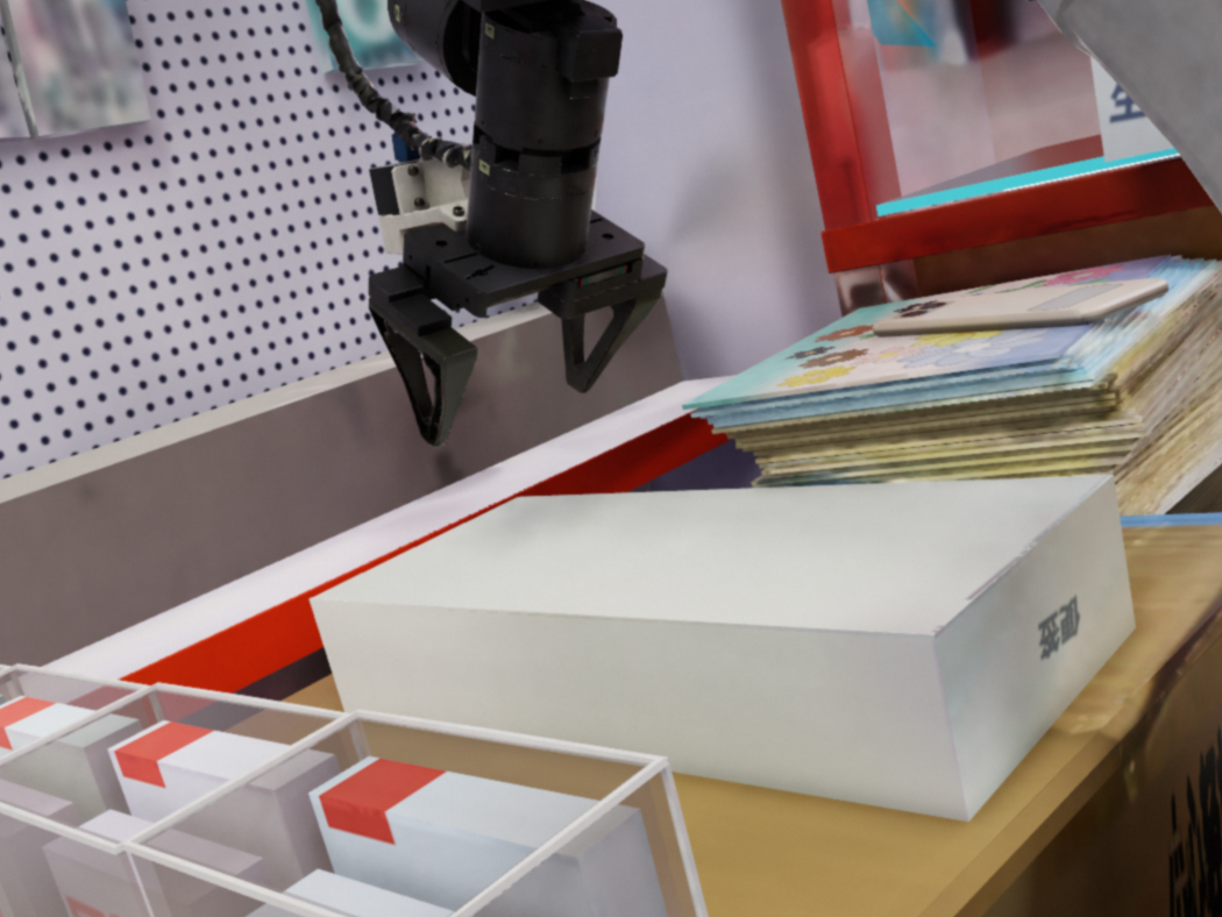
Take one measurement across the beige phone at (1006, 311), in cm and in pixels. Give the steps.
Real span: about 16.6 cm
Edge pixels: (874, 325), (1160, 297)
Span in pixels = sqrt((1160 - 874)^2 + (325 - 297)^2) = 287 px
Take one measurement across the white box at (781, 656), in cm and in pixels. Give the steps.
Real span: about 34.3 cm
Edge pixels: (332, 674), (1120, 644)
Span in pixels = sqrt((1120 - 332)^2 + (674 - 644)^2) = 789 px
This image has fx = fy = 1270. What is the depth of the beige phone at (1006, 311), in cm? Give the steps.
Distance from the camera = focal length * real span / span in pixels = 1270 * 16.6 / 287 = 73.5 cm
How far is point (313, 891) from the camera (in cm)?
26.6
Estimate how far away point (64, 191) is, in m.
0.879
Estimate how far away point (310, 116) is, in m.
1.022
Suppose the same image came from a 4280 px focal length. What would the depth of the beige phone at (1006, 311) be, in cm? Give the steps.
Distance from the camera = focal length * real span / span in pixels = 4280 * 16.6 / 287 = 247.6 cm
